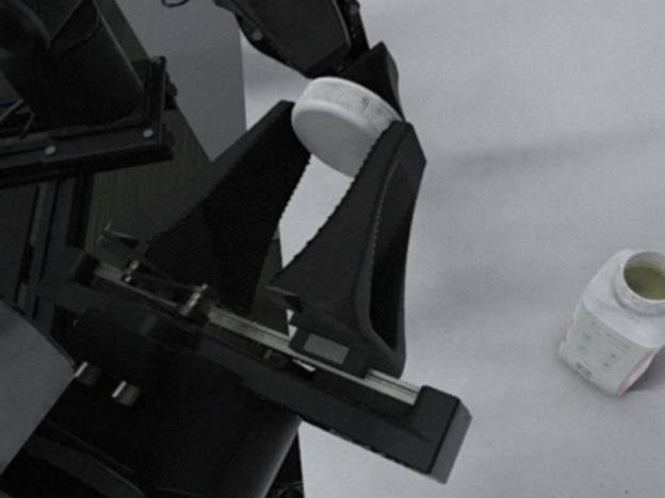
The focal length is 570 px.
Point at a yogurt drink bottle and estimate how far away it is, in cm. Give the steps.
Position in the image: (648, 309)
Edges: (587, 285), (663, 345)
Apparent size = √((663 - 587)² + (345 - 285)²) = 97 px
True size ≈ 5.7 cm
Distance from the camera = focal length × true size / apparent size = 570 × 5.7 / 97 = 33.5 cm
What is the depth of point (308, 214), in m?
0.525
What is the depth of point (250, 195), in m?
0.188
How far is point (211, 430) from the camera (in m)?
0.130
